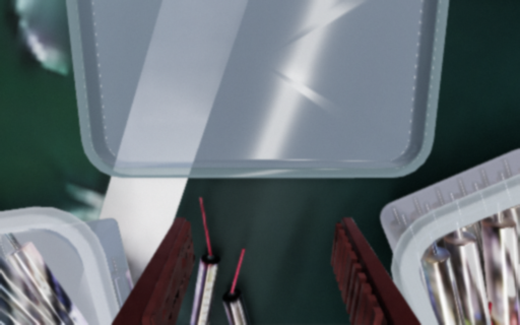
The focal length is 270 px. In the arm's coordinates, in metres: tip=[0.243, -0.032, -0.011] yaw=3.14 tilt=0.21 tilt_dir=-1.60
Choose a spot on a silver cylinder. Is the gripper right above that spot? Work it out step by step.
Silver cylinder: at (51, 285)
Where the gripper would land: (262, 206)
Offset right in the image ≈ -0.114 m
Offset up in the image ≈ -0.039 m
Image right, in the arm's axes = (cos(yaw), sin(yaw)) = (cos(3.14), sin(3.14)) = (-1.000, 0.002)
Image up, in the arm's axes = (-sin(yaw), cos(yaw)) = (-0.002, -1.000)
Move = offset right × image right + offset up × image up = -0.114 × (-1.000, 0.002) + (-0.039) × (-0.002, -1.000) = (0.114, 0.039) m
New position = tip + move = (0.243, -0.032) + (0.114, 0.039) = (0.357, 0.007) m
Distance to move = √(0.114² + 0.039²) = 0.120 m
Lined up (within 0.02 m)? 0.120 ≥ 0.02, so no
